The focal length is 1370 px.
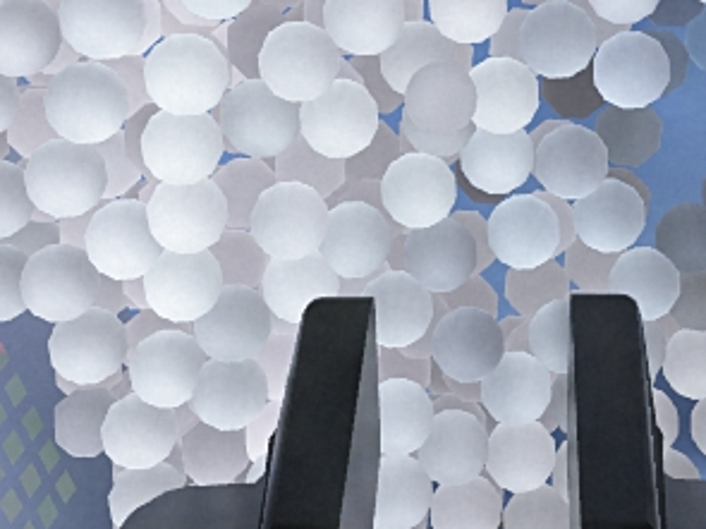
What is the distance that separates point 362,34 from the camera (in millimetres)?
176

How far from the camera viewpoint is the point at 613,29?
0.621 feet

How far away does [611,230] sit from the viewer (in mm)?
194

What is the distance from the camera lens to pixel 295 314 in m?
0.19

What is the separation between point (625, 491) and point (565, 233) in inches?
3.84

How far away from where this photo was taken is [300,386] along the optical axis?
127 millimetres

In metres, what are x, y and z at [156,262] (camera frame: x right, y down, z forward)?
(-0.026, 0.000, 0.191)

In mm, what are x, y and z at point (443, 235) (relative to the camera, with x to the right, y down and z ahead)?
(13, -4, 194)

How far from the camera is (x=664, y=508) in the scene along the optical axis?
0.371 ft

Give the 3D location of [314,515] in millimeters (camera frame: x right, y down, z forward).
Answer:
(-3, 20, 112)

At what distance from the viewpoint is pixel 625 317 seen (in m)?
0.13

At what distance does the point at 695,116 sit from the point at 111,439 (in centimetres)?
9.8

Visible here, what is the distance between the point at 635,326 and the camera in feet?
0.43

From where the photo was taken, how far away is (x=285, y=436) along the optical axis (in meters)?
0.12
